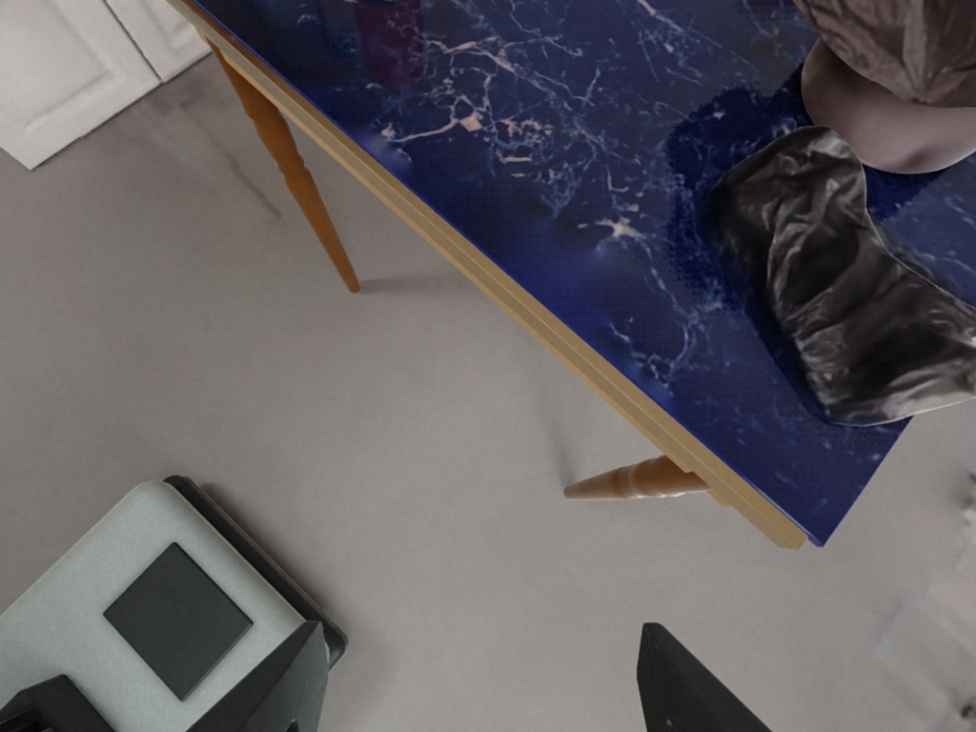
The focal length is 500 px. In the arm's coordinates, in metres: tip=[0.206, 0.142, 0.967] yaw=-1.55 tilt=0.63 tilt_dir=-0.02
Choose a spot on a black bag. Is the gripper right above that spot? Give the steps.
Black bag: at (833, 297)
Where the gripper would land: (471, 522)
Offset right in the picture ≈ 0.262 m
Offset up in the picture ≈ 0.175 m
Picture right, in the arm's axes = (cos(yaw), sin(yaw)) = (cos(-1.55), sin(-1.55)) = (0.021, -1.000)
Picture up, in the arm's axes = (-sin(yaw), cos(yaw)) = (1.000, 0.021)
Move = offset right · picture right + offset up · picture up = 0.262 · (0.021, -1.000) + 0.175 · (1.000, 0.021) = (0.181, -0.258) m
Target = tip + move = (0.206, 0.142) + (0.181, -0.258) = (0.387, -0.116) m
Length of the move = √(0.181² + (-0.258)²) = 0.315 m
Lined up (within 0.02 m)? 0.315 ≥ 0.02, so no
